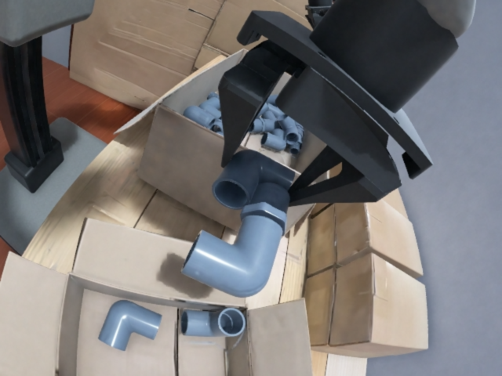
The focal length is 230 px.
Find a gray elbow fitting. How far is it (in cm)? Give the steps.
Location: (232, 189)
Endpoints: (238, 209), (267, 156)
Apparent size = √((267 - 238)² + (209 - 156)²) = 60 px
True size ≈ 4.3 cm
Depth = focal length · true size / apparent size = 230 · 4.3 / 60 = 16.5 cm
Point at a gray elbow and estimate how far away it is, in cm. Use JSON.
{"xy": [291, 138], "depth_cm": 42.3}
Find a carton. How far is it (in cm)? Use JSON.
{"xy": [397, 299], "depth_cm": 19.6}
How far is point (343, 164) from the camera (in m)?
0.118
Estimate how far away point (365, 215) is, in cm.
25.3
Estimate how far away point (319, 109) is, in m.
0.082
